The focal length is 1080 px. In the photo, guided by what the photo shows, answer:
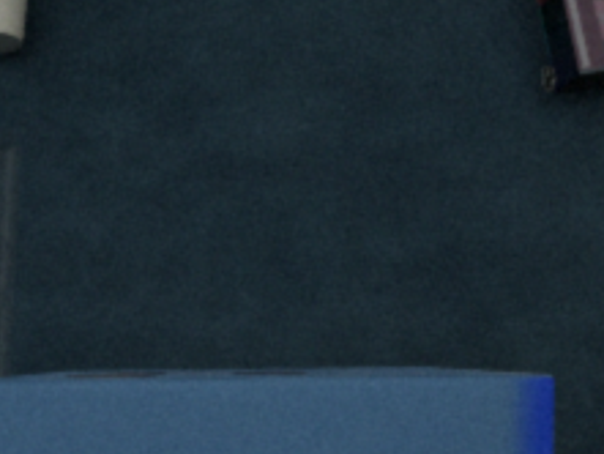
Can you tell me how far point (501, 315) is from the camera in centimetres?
31.2

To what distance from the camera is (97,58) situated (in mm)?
334

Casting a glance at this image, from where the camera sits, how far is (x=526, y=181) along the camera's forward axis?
327 millimetres

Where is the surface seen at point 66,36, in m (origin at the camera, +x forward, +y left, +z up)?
(0.336, 0.073, 0.059)

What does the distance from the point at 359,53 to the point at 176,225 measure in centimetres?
7.9

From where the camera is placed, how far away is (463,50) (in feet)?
1.120

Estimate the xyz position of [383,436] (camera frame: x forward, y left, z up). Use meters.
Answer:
(0.126, -0.009, -0.024)

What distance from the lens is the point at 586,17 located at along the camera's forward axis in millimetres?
329

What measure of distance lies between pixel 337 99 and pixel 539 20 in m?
0.070

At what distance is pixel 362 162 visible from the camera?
326 mm

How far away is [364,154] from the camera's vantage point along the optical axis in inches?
12.89

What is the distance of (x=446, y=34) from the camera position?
13.51 inches

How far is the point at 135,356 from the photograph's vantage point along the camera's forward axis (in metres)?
0.302

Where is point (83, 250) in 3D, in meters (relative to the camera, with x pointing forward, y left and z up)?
(0.312, 0.064, -0.007)
